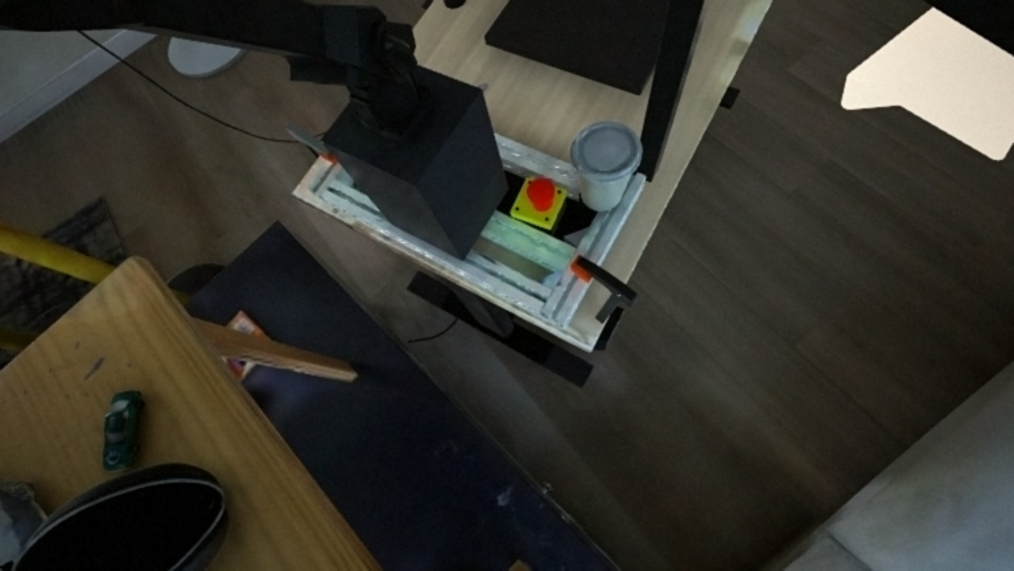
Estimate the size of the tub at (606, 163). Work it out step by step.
True size: about 11.5 cm
Edges: (582, 197), (621, 124)
Size in the image = sqrt((621 - 582)^2 + (197 - 124)^2) = 83 px
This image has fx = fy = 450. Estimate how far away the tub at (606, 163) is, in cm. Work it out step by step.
Distance from the camera = focal length * true size / size in the image = 450 * 11.5 / 83 = 62.3 cm
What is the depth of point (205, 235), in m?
1.674
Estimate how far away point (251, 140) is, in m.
1.794
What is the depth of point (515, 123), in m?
0.802
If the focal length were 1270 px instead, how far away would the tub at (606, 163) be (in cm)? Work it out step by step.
Distance from the camera = focal length * true size / size in the image = 1270 * 11.5 / 83 = 176.0 cm
